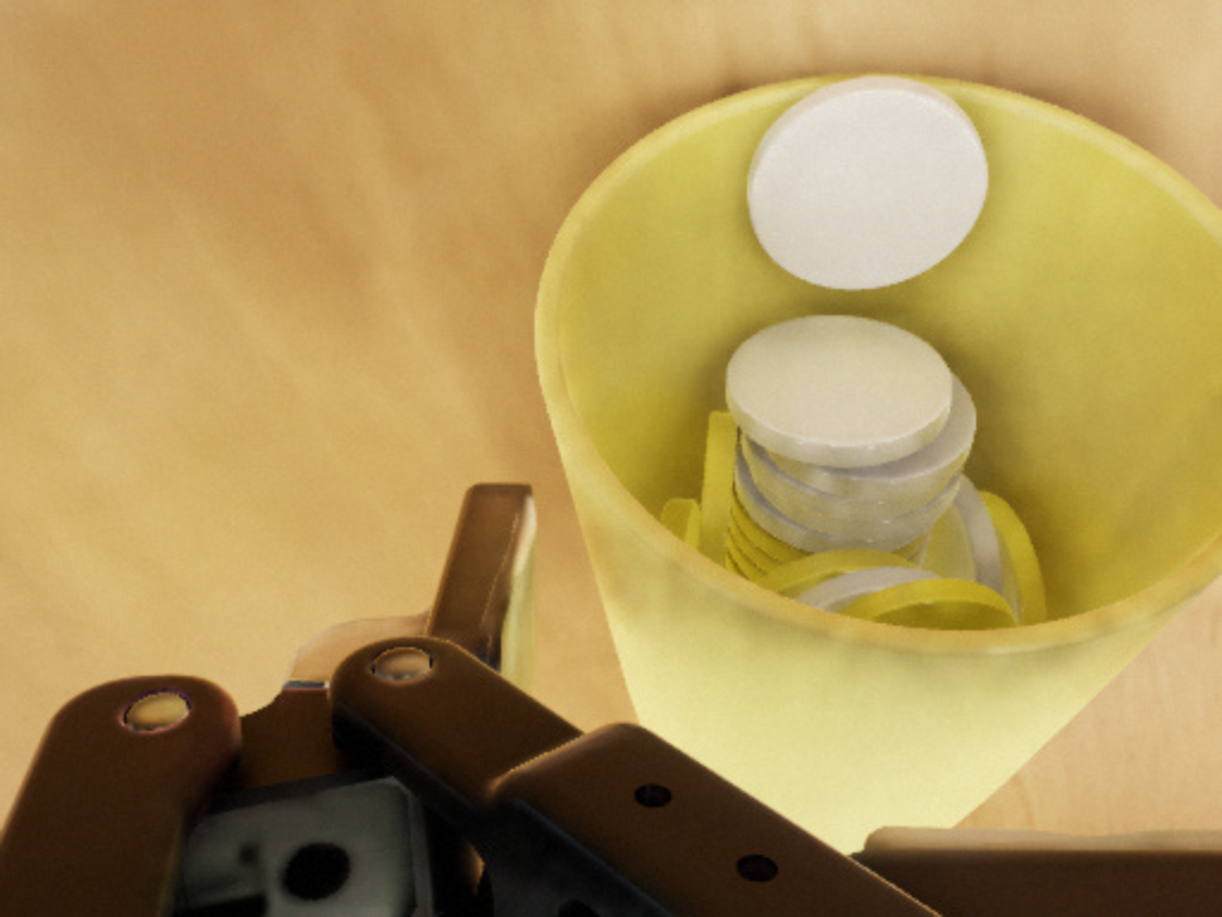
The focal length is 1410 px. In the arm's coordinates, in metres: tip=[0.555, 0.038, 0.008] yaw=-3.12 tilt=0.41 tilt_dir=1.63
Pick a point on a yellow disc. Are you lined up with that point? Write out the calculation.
Yellow disc: at (719, 450)
Spot straight below the gripper: (886, 484)
Offset right in the picture ≈ -0.020 m
Offset up in the picture ≈ -0.002 m
Picture right, in the arm's axes = (cos(yaw), sin(yaw)) = (cos(-3.12), sin(-3.12)) = (-1.000, -0.022)
Picture up, in the arm's axes = (-sin(yaw), cos(yaw)) = (0.022, -1.000)
Move = offset right × picture right + offset up × picture up = -0.020 × (-1.000, -0.022) + (-0.002) × (0.022, -1.000) = (0.020, 0.002) m
Target = tip + move = (0.555, 0.038) + (0.020, 0.002) = (0.575, 0.040) m
Length of the move = √(0.020² + 0.002²) = 0.02010 m
Lined up (within 0.02 m)? 0.02010 ≥ 0.02, so no
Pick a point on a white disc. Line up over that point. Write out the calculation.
White disc: at (884, 185)
Spot straight below the gripper: (886, 484)
Offset right in the picture ≈ -0.001 m
Offset up in the picture ≈ 0.028 m
Picture right, in the arm's axes = (cos(yaw), sin(yaw)) = (cos(-3.12), sin(-3.12)) = (-1.000, -0.022)
Picture up, in the arm's axes = (-sin(yaw), cos(yaw)) = (0.022, -1.000)
Move = offset right × picture right + offset up × picture up = -0.001 × (-1.000, -0.022) + 0.028 × (0.022, -1.000) = (0.002, -0.028) m
Target = tip + move = (0.555, 0.038) + (0.002, -0.028) = (0.557, 0.010) m
Length of the move = √(0.002² + (-0.028)²) = 0.028 m
Lined up already (within 0.02 m)? 0.028 ≥ 0.02, so no
